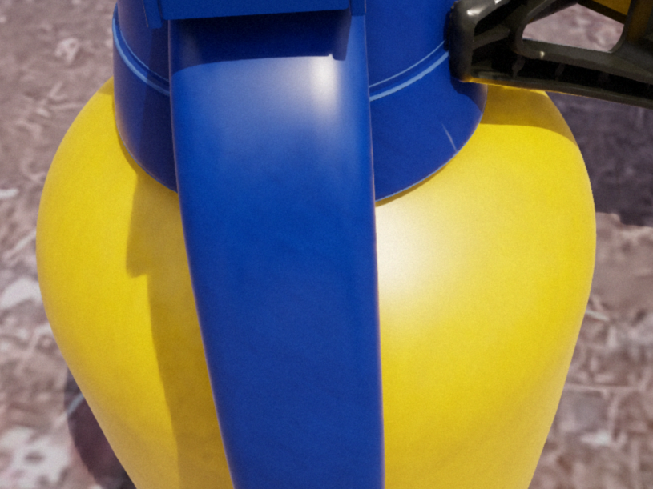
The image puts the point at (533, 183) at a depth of 18 centimeters.
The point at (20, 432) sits 34 centimeters from the camera.
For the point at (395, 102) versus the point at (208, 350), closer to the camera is the point at (208, 350).
